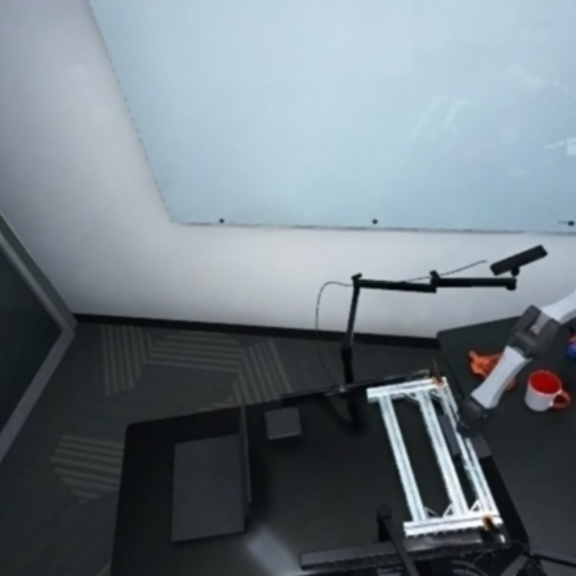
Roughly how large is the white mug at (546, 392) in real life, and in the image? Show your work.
Physical span ≈ 11.6 cm
Edges: (542, 370), (549, 407)
Span in the image = sqrt((549 - 542)^2 + (407 - 370)^2) = 38 px
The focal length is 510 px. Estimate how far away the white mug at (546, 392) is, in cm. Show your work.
Depth = focal length * physical span / span in the image = 510 * 11.6 / 38 = 155.7 cm
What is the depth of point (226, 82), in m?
1.896
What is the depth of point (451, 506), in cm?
148.5
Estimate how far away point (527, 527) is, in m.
1.405
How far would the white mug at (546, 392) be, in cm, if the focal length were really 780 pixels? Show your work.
Depth = focal length * physical span / span in the image = 780 * 11.6 / 38 = 238.1 cm
